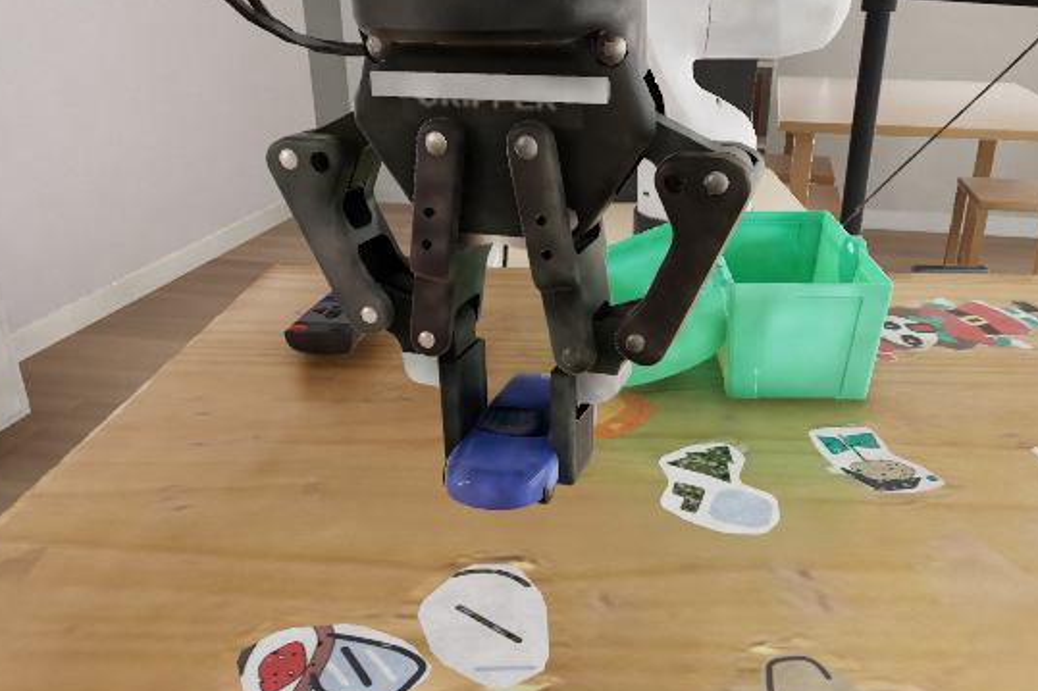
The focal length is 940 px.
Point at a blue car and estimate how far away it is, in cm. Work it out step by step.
Position in the image: (513, 449)
Opposite edges: (460, 441), (550, 441)
Size in pixels = 550 - 460 = 90 px
Real size: about 2.7 cm
Depth = focal length * real size / size in pixels = 940 * 2.7 / 90 = 28.2 cm
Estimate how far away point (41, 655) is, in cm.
29.6
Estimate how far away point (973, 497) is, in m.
0.386
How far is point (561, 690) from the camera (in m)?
0.284
